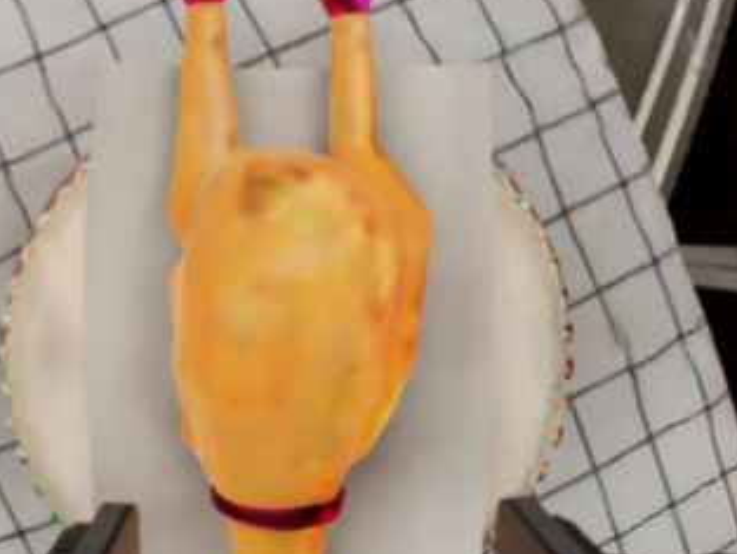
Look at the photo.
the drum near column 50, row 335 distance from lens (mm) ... 259
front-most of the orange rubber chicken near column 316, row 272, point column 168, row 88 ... orange rubber chicken near column 316, row 272
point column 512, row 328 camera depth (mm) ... 281
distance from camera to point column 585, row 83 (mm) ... 420
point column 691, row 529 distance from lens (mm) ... 450
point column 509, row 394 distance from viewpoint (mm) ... 283
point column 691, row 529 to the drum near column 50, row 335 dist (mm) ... 386
